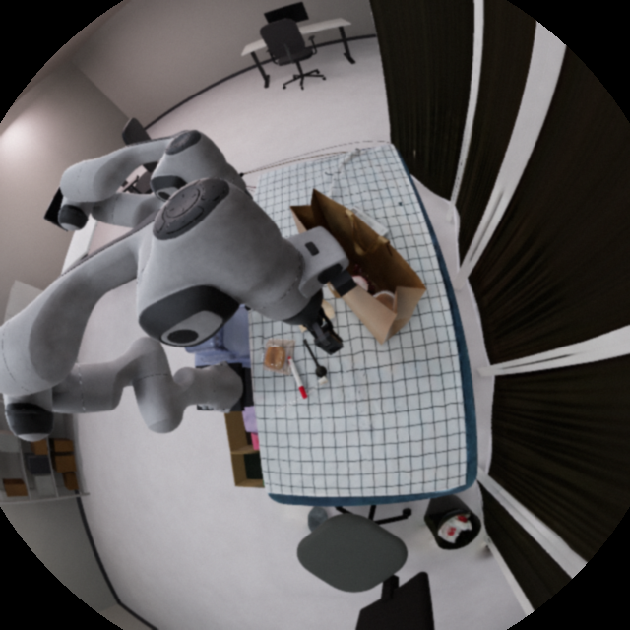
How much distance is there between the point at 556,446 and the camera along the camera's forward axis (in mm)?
424

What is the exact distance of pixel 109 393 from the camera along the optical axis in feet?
1.289

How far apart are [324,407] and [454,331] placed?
47.0cm

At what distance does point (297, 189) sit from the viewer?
1.011 meters

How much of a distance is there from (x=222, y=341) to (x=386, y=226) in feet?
2.466

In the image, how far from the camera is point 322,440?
2.371ft

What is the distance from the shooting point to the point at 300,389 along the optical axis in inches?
29.58

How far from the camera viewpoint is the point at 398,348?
73.6 centimetres

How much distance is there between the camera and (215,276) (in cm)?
19.6

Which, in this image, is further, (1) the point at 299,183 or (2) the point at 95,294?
(1) the point at 299,183

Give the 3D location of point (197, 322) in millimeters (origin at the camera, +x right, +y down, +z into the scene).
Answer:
(-108, 7, 216)

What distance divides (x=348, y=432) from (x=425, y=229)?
72.3 cm

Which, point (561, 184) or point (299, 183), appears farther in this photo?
point (299, 183)

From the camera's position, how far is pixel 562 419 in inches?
16.73

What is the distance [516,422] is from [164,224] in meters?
1.164

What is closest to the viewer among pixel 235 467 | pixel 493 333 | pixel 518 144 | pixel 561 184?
pixel 561 184

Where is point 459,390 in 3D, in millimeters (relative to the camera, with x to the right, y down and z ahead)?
(431, 225, 652)
